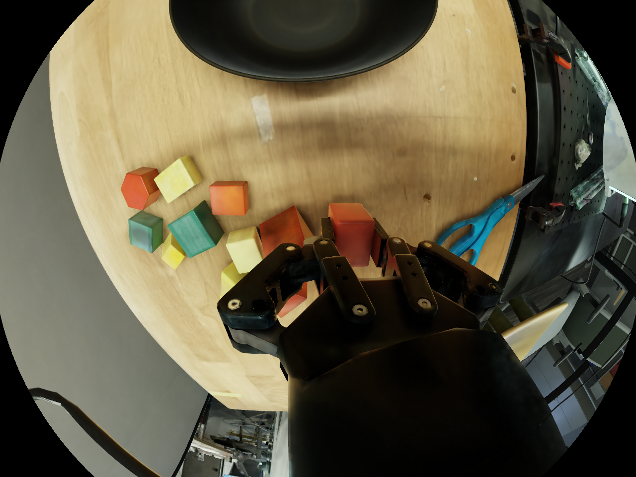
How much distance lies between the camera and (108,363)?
36.0 centimetres

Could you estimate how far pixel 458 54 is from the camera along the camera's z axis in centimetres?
13.3

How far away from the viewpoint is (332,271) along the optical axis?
0.312ft

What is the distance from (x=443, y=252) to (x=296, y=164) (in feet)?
0.45

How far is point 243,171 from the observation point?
18.8 centimetres

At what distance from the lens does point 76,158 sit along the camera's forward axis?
154 mm

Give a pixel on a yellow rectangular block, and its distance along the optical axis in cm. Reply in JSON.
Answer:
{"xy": [173, 189], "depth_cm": 17.1}

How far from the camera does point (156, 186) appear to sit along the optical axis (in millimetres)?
174

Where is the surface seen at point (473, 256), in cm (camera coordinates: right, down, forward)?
(19.7, 2.2, 23.7)

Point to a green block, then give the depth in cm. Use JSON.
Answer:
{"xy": [190, 234], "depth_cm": 18.5}

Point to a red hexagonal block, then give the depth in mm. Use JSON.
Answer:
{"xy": [135, 192], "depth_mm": 160}

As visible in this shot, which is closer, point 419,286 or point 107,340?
point 419,286

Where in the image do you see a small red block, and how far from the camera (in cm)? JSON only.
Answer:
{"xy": [225, 203], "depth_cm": 18.4}

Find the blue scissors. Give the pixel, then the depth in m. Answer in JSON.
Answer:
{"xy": [497, 209], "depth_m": 0.203}

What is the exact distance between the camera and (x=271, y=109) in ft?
0.54

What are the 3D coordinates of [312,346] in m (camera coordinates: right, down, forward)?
(-0.002, 0.035, 0.068)

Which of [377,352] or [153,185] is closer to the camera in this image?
[377,352]

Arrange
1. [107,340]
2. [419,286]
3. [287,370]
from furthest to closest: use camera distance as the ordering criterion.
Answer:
[107,340] → [419,286] → [287,370]

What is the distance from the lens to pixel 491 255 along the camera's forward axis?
0.806 feet

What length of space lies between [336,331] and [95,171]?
12.23 inches

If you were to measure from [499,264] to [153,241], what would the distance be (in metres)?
0.44

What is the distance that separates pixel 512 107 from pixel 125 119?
41.4 cm
